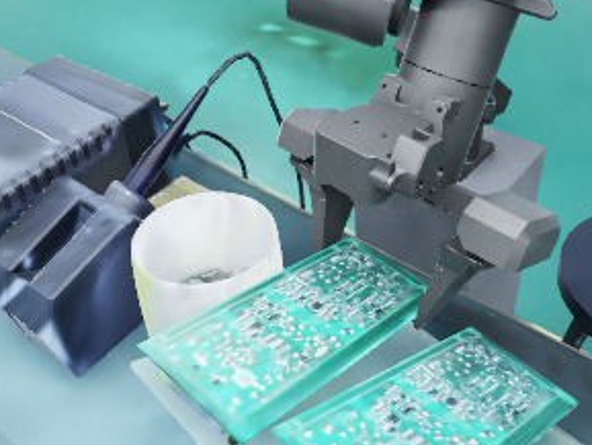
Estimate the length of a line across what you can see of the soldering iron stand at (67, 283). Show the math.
Actual size ≈ 13.1 cm
Opposite edges: (20, 334), (147, 199)
Size in pixels = √((147 - 20)² + (334 - 199)²) = 185 px
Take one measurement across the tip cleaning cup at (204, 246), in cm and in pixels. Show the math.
Actual size ≈ 10.0 cm
Opposite edges: (135, 282), (270, 214)
Size in pixels = √((270 - 135)² + (282 - 214)²) = 151 px
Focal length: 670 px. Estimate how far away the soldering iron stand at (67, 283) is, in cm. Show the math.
Distance = focal length × actual size / size in pixels = 670 × 13.1 / 185 = 47.4 cm
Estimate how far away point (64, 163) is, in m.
0.504
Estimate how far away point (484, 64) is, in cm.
38.0
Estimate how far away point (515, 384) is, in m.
0.409
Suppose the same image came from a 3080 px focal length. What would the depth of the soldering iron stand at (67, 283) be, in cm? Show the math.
Distance = focal length × actual size / size in pixels = 3080 × 13.1 / 185 = 218.1 cm
